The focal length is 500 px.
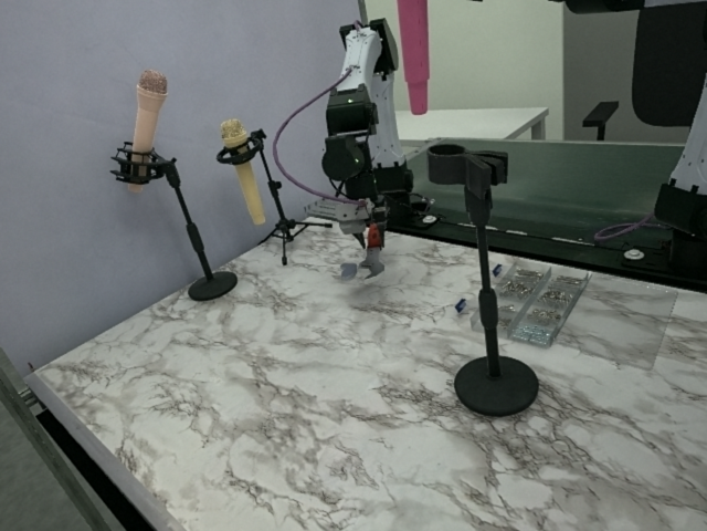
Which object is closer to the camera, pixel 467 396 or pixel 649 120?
pixel 467 396

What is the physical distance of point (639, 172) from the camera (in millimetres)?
1201

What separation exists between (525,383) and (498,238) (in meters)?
0.461

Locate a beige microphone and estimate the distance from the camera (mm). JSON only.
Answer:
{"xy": [152, 87], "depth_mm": 894}

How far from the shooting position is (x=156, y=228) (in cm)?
111.0

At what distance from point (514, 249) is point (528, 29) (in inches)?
57.90

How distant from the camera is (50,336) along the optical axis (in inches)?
39.24

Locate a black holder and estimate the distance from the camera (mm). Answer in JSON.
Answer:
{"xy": [206, 291], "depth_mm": 1071}

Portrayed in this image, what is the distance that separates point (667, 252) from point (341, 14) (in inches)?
40.10

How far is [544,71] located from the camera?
2.109 meters

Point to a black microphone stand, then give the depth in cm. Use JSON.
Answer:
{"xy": [509, 382], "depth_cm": 66.2}

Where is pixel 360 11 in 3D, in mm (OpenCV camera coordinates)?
(20, -722, 1435)

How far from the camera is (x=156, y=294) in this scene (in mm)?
1137

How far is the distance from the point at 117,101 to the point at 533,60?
1.738 meters

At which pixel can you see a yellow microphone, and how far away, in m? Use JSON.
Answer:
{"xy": [255, 202], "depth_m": 1.098}

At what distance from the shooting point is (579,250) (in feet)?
3.135

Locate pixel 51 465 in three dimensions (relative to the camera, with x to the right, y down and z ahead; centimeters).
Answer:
(-62.7, 41.4, 104.5)

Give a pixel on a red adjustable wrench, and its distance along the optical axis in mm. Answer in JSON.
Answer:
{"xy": [369, 264], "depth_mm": 915}

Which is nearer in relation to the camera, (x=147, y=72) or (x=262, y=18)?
(x=147, y=72)

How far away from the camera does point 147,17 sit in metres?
1.017

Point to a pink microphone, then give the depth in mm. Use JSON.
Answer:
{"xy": [417, 11], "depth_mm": 553}

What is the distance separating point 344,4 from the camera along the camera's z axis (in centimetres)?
138.5

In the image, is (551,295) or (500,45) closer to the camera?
(551,295)
